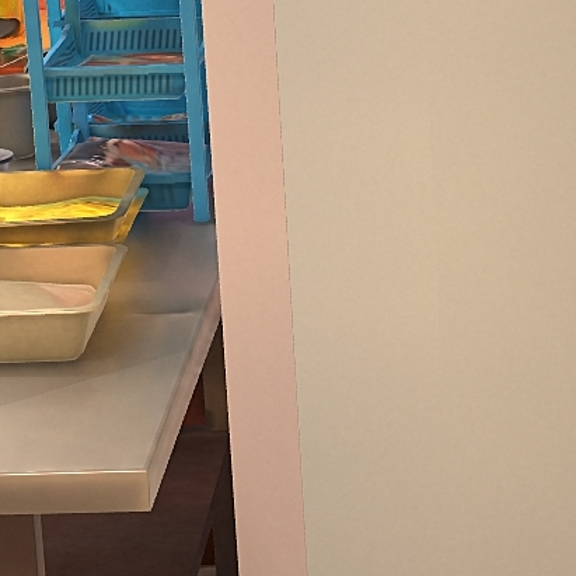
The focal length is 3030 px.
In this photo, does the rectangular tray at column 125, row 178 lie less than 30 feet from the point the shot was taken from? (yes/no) yes
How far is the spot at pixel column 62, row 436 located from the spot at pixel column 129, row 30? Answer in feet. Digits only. 3.6
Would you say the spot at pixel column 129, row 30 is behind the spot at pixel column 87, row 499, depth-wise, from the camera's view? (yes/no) yes
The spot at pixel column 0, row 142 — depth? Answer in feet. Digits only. 12.7
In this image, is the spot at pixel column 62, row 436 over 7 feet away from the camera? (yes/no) yes
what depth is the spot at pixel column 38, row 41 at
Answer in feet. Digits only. 11.4
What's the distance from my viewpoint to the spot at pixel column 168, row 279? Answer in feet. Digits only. 10.8
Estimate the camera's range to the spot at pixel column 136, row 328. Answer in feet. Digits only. 10.2
